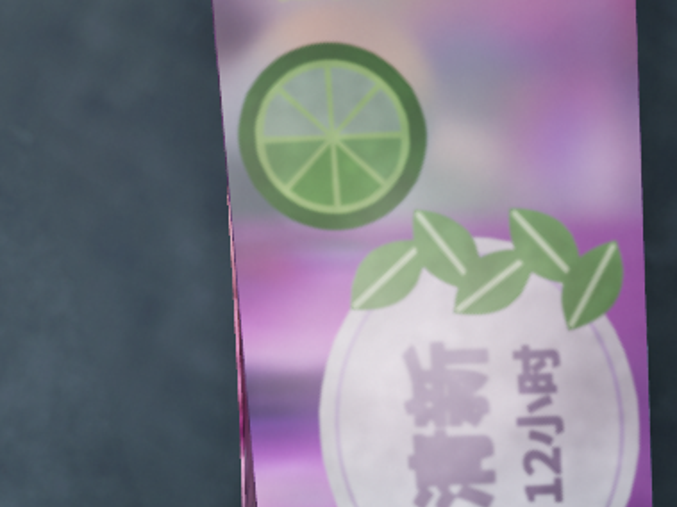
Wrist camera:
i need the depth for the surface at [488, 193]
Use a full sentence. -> Looking through the camera, the surface at [488, 193] is about 5.5 in away.
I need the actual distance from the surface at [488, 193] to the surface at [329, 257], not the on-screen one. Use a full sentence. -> The estimated distance from the surface at [329, 257] to the surface at [488, 193] is 0.9 in.
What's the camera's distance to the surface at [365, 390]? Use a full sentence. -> The range from the camera to the surface at [365, 390] is 5.6 in.
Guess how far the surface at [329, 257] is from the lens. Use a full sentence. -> Along the camera's viewing axis, the surface at [329, 257] is 5.6 in out.
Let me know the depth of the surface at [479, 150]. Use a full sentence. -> The range from the camera to the surface at [479, 150] is 5.5 in.
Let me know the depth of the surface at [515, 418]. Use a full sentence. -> From where the picture was taken, the surface at [515, 418] is about 5.6 in away.
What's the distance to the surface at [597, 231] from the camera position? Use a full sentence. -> The distance from the camera to the surface at [597, 231] is 5.5 in.
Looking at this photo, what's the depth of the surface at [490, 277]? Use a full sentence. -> From the lens, the surface at [490, 277] is about 5.6 in away.
